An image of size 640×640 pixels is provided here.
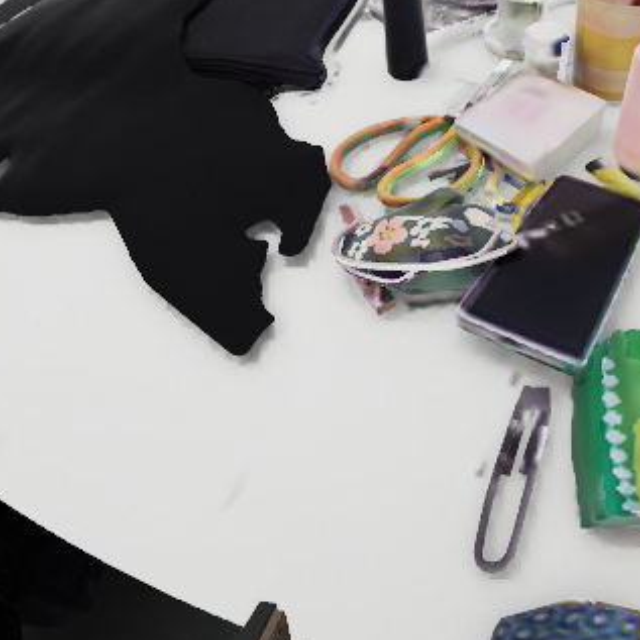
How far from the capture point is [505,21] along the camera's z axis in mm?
500

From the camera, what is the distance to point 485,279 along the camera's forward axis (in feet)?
1.14

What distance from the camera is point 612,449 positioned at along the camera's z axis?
0.27 meters

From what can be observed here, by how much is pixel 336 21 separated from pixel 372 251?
13.68 inches

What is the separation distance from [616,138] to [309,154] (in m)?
0.23

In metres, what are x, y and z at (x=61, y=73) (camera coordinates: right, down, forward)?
(-0.314, -0.264, 0.627)

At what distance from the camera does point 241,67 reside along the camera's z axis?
548 millimetres

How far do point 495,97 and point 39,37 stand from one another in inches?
23.18

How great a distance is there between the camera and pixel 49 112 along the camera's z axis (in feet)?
1.95

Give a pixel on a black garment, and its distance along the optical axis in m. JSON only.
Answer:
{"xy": [81, 59], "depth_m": 0.616}

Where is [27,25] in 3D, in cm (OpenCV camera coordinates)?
(-42.6, -37.1, 70.8)

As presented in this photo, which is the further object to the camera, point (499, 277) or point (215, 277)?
point (215, 277)

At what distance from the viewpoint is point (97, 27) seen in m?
0.64

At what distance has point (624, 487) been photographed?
251 millimetres

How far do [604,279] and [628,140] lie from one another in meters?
0.12

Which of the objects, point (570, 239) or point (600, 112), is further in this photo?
point (600, 112)

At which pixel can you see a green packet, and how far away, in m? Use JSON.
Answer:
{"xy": [634, 439], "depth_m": 0.264}

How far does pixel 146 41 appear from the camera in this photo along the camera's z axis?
592 millimetres

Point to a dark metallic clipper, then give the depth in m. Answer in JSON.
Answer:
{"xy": [538, 431], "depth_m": 0.307}

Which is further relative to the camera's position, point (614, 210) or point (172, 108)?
point (172, 108)
